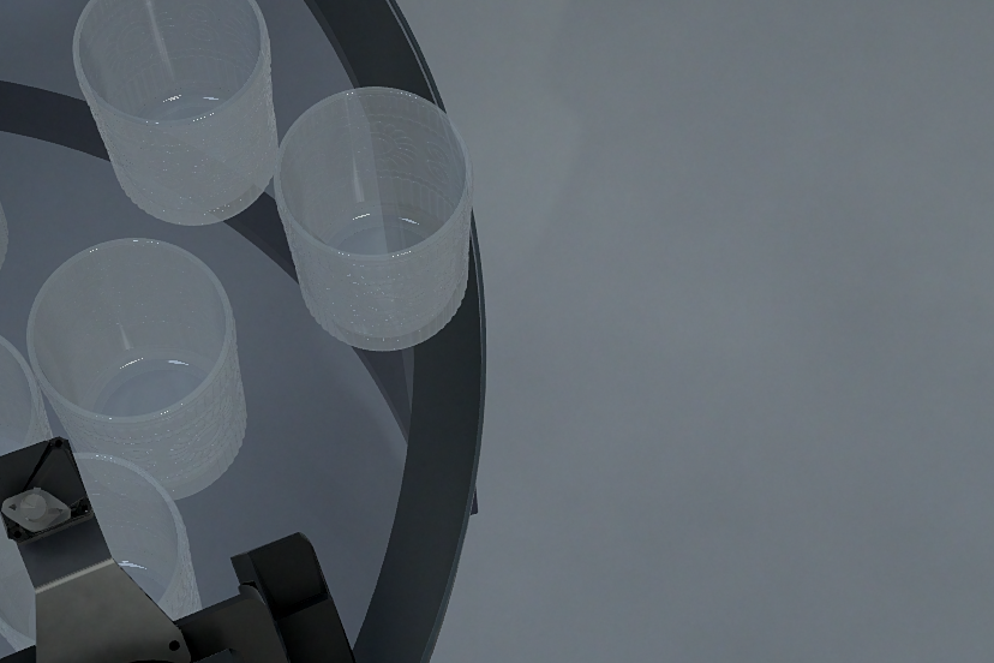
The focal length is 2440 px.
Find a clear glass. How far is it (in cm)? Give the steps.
Location: (375, 178)
Opposite edges: (373, 86), (373, 350)
Span in pixels = 350 − 86 = 264 px
Real span ≈ 11.3 cm
Depth = focal length × real span / span in pixels = 2440 × 11.3 / 264 = 104.4 cm
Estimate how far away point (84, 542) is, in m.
0.74
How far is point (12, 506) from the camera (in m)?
0.72
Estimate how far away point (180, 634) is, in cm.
75.8
